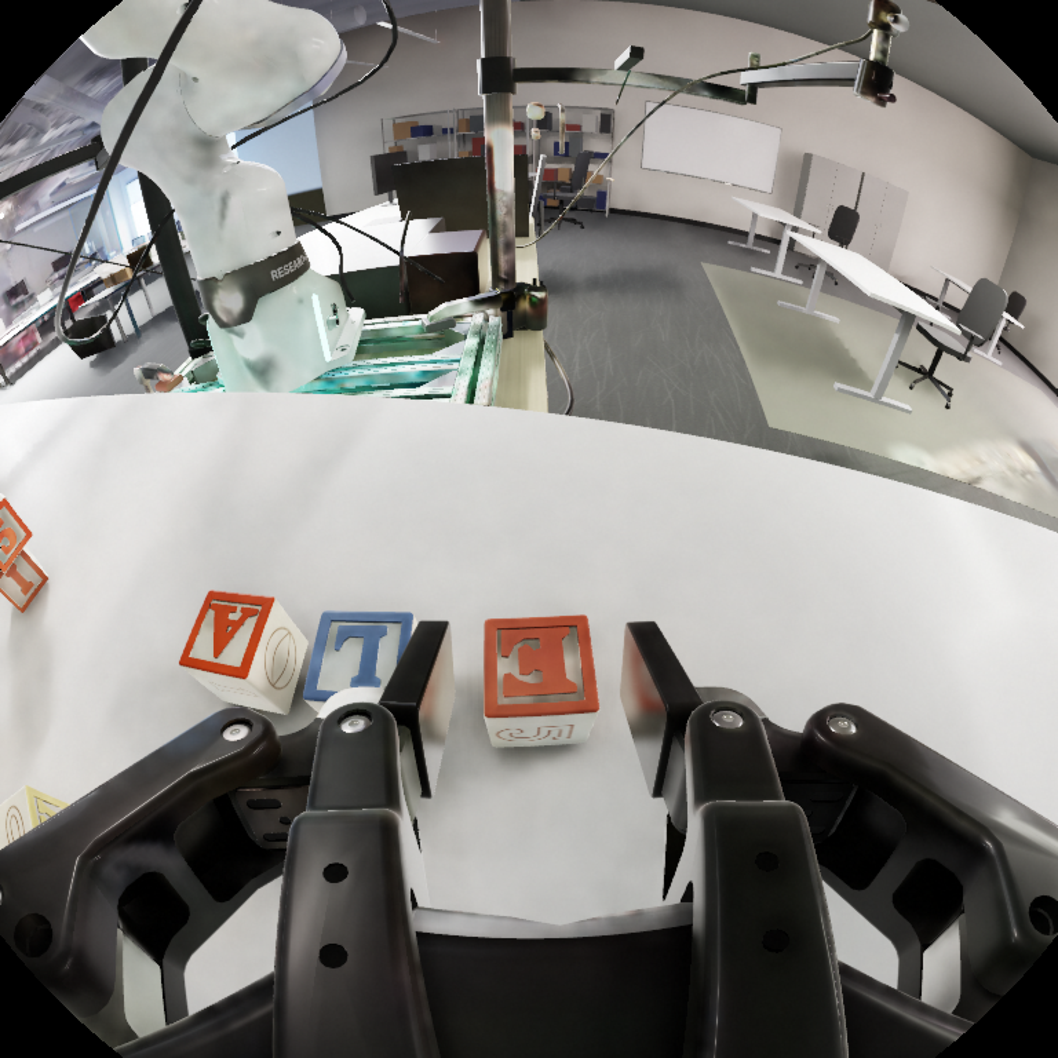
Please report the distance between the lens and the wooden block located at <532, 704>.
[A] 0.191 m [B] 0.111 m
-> [B]
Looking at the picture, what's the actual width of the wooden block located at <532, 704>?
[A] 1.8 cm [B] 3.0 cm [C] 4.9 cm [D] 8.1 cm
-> [B]
